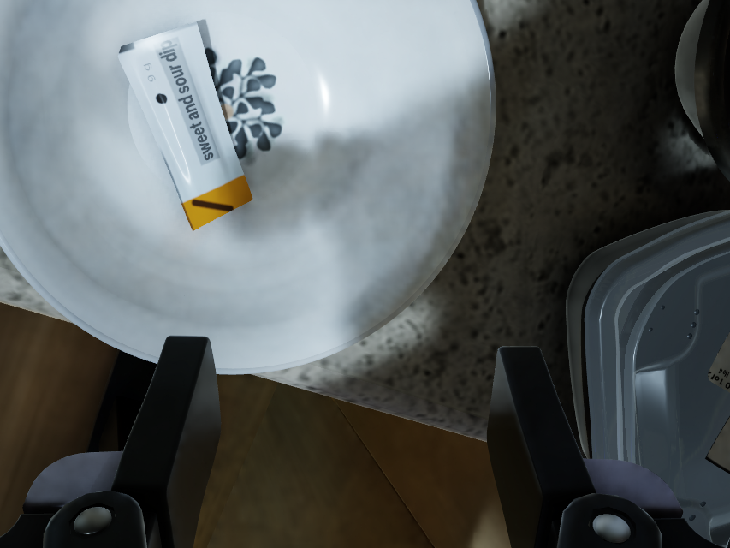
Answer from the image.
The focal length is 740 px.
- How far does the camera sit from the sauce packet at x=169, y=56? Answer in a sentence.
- The sauce packet at x=169, y=56 sits about 24.0 centimeters away.
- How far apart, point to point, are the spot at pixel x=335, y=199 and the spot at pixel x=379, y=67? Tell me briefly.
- About 4.9 centimeters.
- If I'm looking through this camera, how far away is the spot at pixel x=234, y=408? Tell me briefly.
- 123.1 centimeters or so.
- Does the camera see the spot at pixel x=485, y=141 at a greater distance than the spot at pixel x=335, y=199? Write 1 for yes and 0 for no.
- 0
